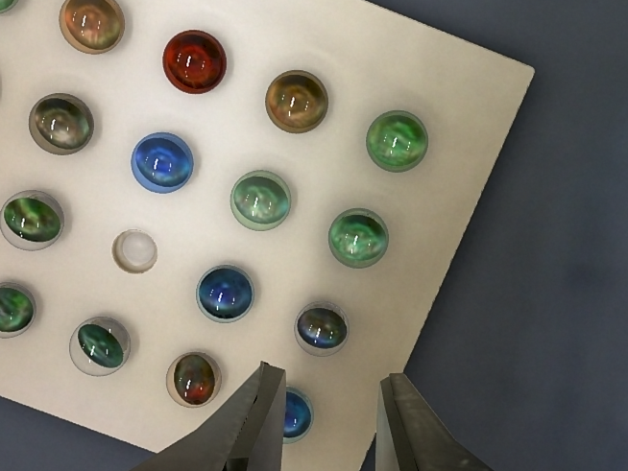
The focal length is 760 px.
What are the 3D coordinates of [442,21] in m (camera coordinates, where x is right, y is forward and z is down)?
(0.030, 0.177, -0.050)

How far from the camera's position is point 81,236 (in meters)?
0.186

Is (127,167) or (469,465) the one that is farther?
(127,167)

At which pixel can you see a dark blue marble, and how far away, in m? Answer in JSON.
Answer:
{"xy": [230, 291], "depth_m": 0.176}

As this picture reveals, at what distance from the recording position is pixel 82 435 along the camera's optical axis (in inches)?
8.16

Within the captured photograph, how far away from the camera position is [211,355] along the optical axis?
0.629 feet

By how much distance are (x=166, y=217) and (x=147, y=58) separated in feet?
0.124

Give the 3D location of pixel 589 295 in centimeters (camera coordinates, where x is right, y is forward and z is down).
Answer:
(6.9, 19.1, 1.5)

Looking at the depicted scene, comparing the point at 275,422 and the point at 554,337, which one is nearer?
the point at 275,422

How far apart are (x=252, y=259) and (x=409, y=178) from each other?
1.68 inches

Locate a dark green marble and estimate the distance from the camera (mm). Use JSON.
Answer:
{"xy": [7, 320], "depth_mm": 181}

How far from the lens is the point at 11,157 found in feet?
0.599

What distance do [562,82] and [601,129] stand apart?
0.60 inches

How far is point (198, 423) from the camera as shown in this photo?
19.6 cm

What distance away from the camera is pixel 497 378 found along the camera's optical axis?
19.7 cm

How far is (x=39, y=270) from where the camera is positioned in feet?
0.620

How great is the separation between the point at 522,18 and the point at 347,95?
0.148 feet

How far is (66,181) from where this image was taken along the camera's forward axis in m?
0.183

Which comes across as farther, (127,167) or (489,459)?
(489,459)

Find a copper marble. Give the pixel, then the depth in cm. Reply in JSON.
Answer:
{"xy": [101, 22], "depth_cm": 16.4}
